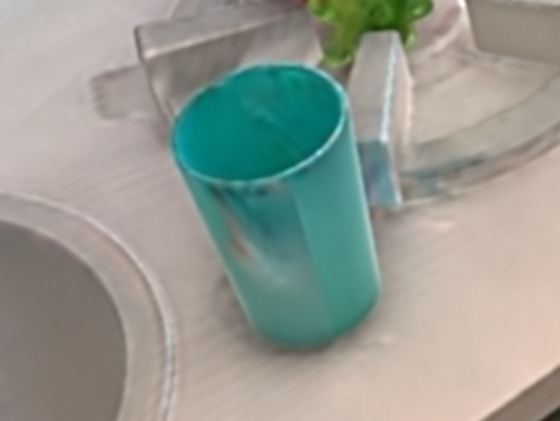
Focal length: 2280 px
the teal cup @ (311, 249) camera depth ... 19.9 inches.
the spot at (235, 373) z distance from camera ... 20.8 inches.
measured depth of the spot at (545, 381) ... 19.9 inches.
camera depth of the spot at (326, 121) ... 20.4 inches.
